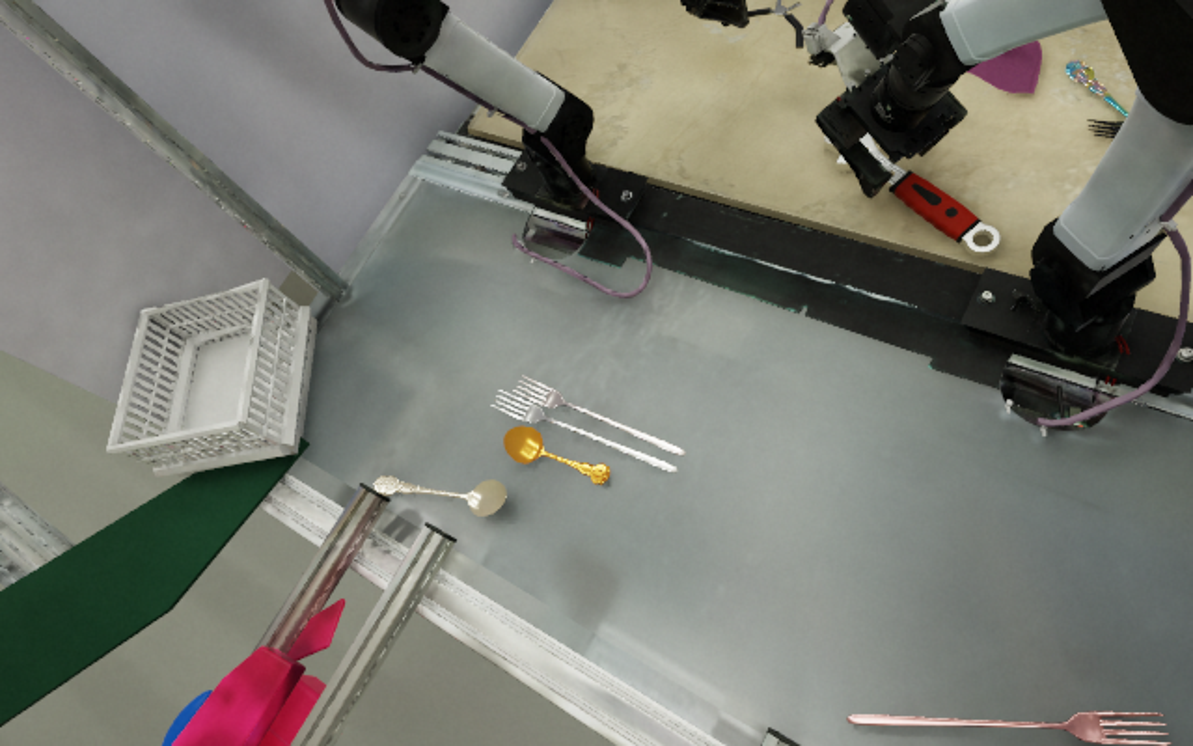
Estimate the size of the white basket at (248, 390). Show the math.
Physical size ≈ 23.1 cm
Edge pixels: (126, 366), (308, 390)
Size in pixels = √((308 - 126)² + (390 - 366)²) = 184 px
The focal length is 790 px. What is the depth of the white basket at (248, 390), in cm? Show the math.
Distance from the camera = focal length · physical size / size in pixels = 790 · 23.1 / 184 = 99.2 cm
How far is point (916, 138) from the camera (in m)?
0.81
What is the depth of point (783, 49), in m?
1.06
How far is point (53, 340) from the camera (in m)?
0.99
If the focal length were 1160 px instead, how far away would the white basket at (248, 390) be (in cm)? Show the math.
Distance from the camera = focal length · physical size / size in pixels = 1160 · 23.1 / 184 = 145.6 cm
